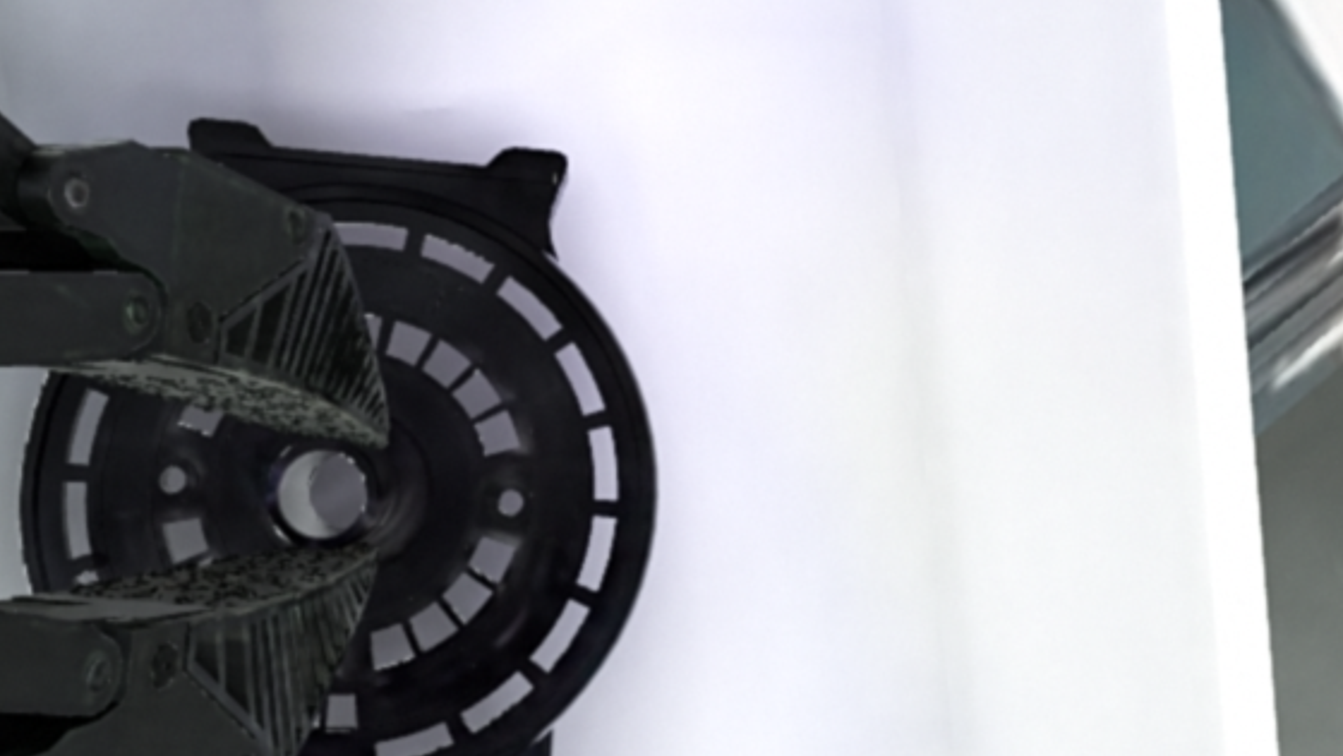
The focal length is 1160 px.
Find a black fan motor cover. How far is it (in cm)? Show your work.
Location: (504, 224)
Endpoints: (16, 492), (652, 550)
Size in the image = √((652 - 16)² + (550 - 492)²) = 639 px
Actual size ≈ 11.3 cm
Depth = focal length · actual size / size in the image = 1160 · 11.3 / 639 = 20.5 cm
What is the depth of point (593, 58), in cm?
24.6
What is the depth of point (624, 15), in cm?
24.6
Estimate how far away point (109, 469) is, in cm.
20.8
